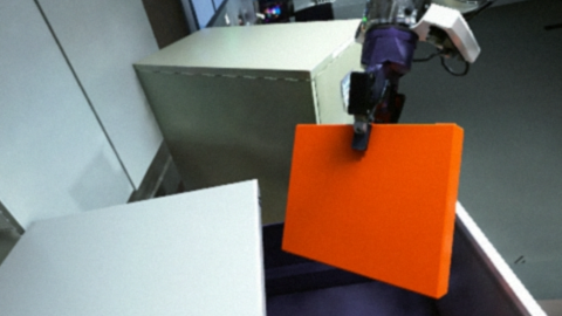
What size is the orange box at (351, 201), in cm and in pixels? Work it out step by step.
Actual span ~ 23.9 cm
Endpoints: (288, 195), (455, 212)
Span in pixels = sqrt((455 - 288)**2 + (212 - 195)**2) = 168 px
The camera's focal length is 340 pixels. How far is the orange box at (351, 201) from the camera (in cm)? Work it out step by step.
Distance from the camera = focal length * actual span / span in pixels = 340 * 23.9 / 168 = 48.4 cm
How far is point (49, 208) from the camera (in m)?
0.751
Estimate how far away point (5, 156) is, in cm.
66.0
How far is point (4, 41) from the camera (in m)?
0.691
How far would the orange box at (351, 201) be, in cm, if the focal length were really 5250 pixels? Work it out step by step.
Distance from the camera = focal length * actual span / span in pixels = 5250 * 23.9 / 168 = 746.9 cm
